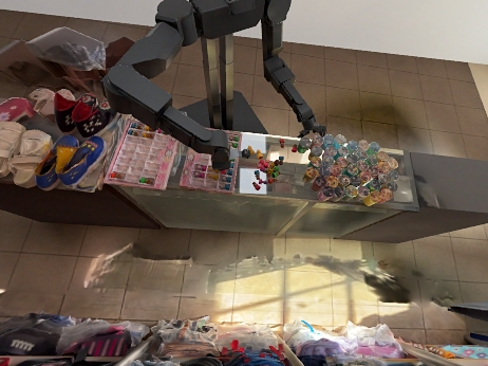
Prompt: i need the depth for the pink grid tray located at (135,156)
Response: about 101.0 centimetres

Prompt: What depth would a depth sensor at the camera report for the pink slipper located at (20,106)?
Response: about 97.3 centimetres

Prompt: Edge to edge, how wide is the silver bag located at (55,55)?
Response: about 52.3 centimetres

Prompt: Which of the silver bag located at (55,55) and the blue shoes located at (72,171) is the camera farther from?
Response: the silver bag

